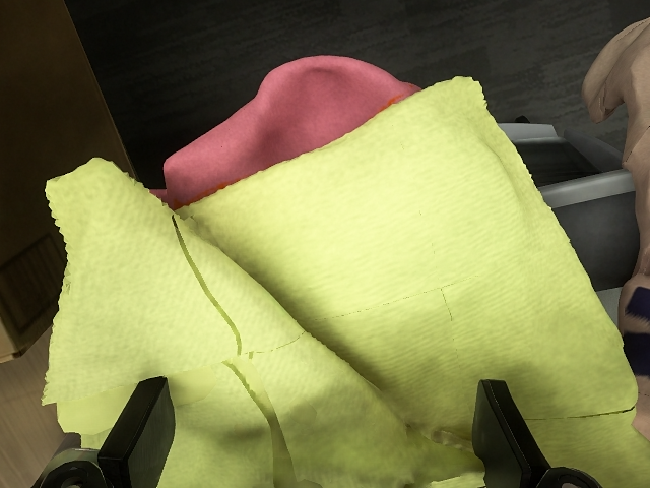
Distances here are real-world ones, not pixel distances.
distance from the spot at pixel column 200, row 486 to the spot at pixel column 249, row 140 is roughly 106 mm
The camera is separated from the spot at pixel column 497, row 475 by 135 mm.
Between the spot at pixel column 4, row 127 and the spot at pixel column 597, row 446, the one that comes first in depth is the spot at pixel column 597, row 446.
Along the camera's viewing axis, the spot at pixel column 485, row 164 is 160 mm out.
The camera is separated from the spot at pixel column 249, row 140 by 175 mm.
